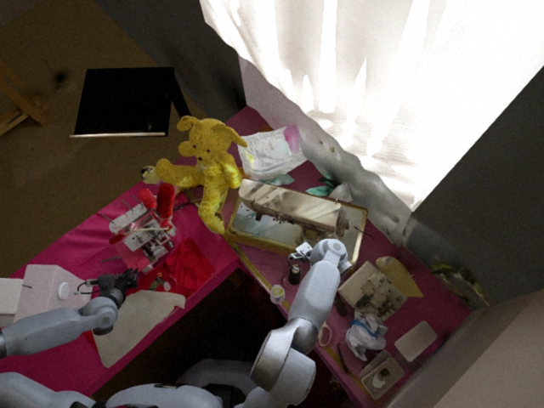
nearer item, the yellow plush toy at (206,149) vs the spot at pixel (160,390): the spot at pixel (160,390)
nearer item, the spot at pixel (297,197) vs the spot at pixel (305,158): the spot at pixel (297,197)
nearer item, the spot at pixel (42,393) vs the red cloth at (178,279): the spot at pixel (42,393)
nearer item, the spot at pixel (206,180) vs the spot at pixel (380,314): the spot at pixel (380,314)
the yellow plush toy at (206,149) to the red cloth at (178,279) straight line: 0.52 m
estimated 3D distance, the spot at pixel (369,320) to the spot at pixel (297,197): 0.49 m
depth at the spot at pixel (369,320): 1.45 m
